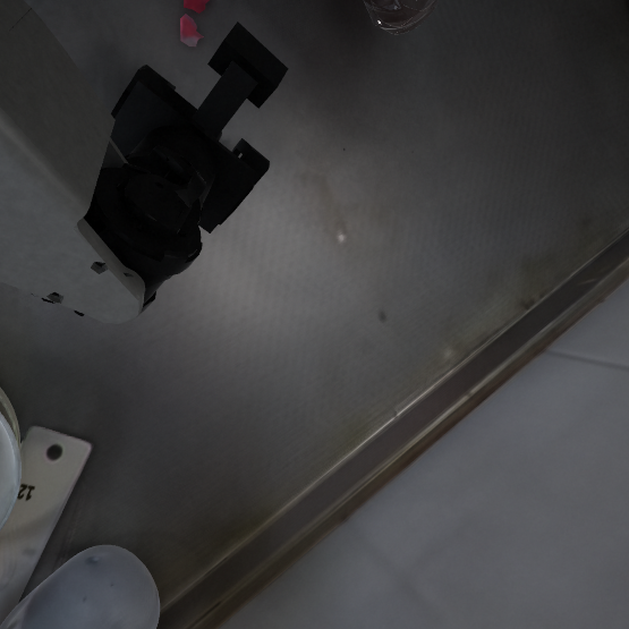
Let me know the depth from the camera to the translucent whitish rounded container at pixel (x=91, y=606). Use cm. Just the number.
40.2
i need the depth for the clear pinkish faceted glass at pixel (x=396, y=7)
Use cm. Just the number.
49.4
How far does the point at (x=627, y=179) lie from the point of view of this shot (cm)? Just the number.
70.9
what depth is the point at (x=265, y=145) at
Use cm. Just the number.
50.3
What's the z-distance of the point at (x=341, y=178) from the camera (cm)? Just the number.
53.9
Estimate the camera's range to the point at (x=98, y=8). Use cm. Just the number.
43.3
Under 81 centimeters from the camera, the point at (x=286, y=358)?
yes
